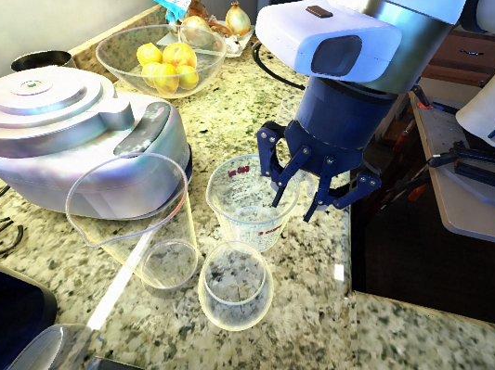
Please give distance of the clear drinking glass @ (242, 272) from the tall clear container @ (128, 219). [cm]
16.3 cm.
need width of the clear drinking glass @ (242, 272)
[cm]
7.8 cm.
i need the depth for the clear drinking glass @ (242, 272)
[cm]
34.3 cm.
From where this photo was taken, how far away is the tall clear container @ (128, 219) in cm?
29.2 cm.
what depth is the onion @ (240, 18) at
[cm]
82.6 cm.
